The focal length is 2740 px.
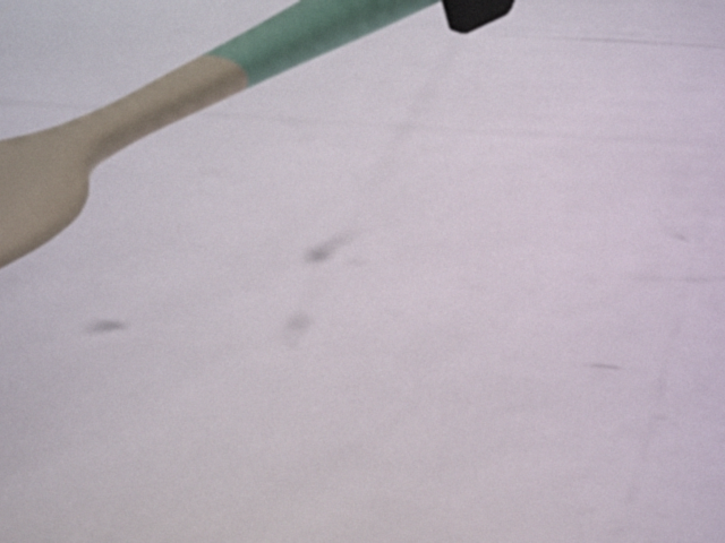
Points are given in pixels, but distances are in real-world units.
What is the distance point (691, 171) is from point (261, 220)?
0.332 ft

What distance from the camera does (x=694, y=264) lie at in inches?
23.05

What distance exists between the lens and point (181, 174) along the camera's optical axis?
638mm

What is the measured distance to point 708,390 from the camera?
20.96 inches

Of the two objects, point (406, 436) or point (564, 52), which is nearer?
point (406, 436)

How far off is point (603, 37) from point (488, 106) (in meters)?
0.057

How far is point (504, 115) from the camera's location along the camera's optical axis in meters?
0.666

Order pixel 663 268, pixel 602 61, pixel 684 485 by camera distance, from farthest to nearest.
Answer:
pixel 602 61, pixel 663 268, pixel 684 485

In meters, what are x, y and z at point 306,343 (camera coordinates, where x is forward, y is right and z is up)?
(0.556, -0.011, -0.015)

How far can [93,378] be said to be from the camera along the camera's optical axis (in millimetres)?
544

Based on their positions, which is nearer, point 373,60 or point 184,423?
point 184,423

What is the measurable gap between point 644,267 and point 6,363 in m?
0.138

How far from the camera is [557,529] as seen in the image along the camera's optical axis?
1.592 ft

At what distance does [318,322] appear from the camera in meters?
0.564

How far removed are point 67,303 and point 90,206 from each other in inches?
2.02

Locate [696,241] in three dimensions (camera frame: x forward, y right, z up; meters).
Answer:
(0.596, 0.073, 0.007)

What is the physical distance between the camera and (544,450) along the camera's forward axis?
512mm
